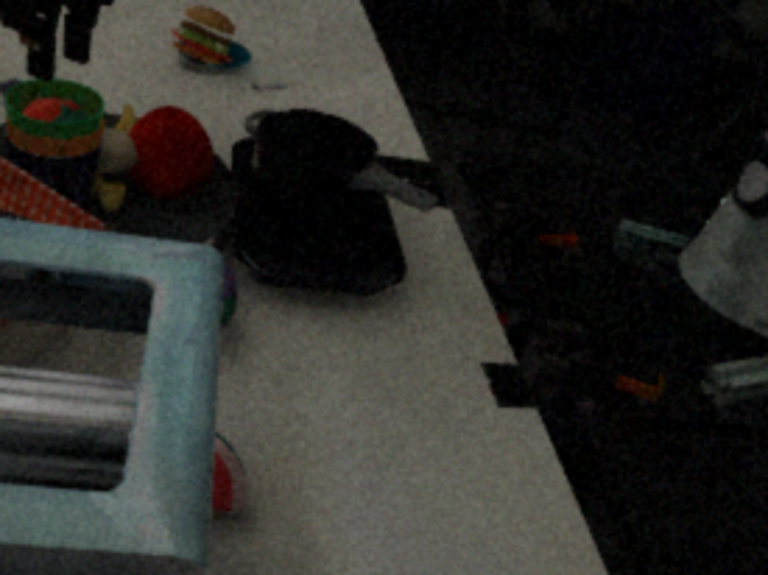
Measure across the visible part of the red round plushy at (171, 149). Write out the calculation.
True size ≈ 8.4 cm
Edges: (171, 106), (171, 197)
Size in the image = 197 − 106 = 91 px
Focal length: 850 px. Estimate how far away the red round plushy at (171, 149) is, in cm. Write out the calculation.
Distance = focal length × true size ÷ size in the image = 850 × 8.4 ÷ 91 = 78.5 cm
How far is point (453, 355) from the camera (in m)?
0.714
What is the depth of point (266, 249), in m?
0.779
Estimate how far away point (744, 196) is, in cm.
72.2
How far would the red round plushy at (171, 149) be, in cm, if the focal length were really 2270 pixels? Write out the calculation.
Distance = focal length × true size ÷ size in the image = 2270 × 8.4 ÷ 91 = 209.5 cm
